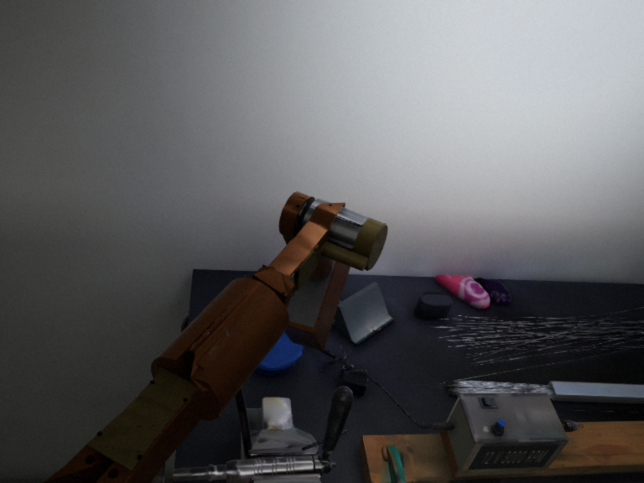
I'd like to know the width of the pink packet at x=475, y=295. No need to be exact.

About 5 cm.

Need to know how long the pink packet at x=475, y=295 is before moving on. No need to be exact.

About 9 cm.

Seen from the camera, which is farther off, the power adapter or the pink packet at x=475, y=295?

The pink packet.

